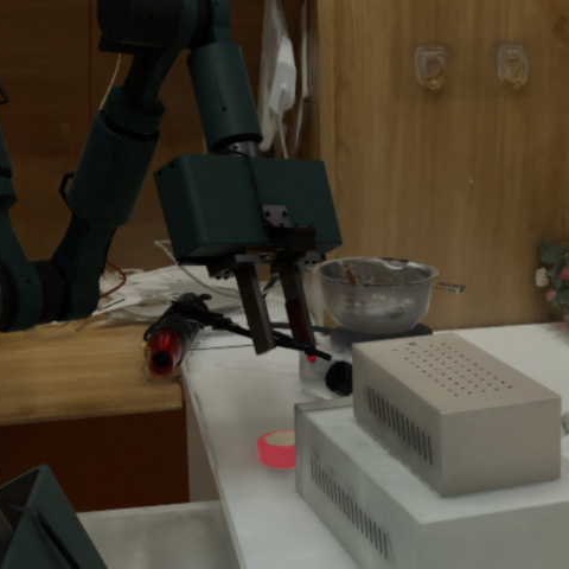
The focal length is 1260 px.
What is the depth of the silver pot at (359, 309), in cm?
122.5
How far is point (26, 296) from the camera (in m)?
1.107
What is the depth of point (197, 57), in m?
1.028
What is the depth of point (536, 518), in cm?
79.8
